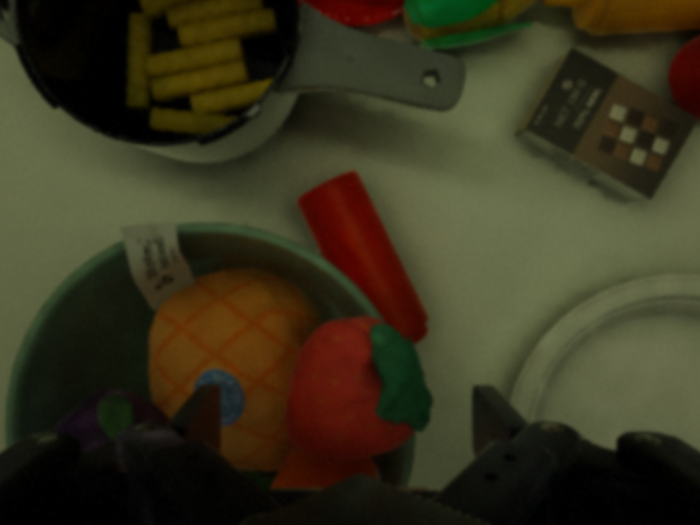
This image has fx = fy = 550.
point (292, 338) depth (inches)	9.0
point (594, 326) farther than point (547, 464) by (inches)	7.6
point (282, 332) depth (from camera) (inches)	8.9
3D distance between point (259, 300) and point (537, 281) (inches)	6.3
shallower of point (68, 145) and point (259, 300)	point (259, 300)
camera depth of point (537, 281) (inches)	12.0
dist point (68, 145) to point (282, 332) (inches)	7.0
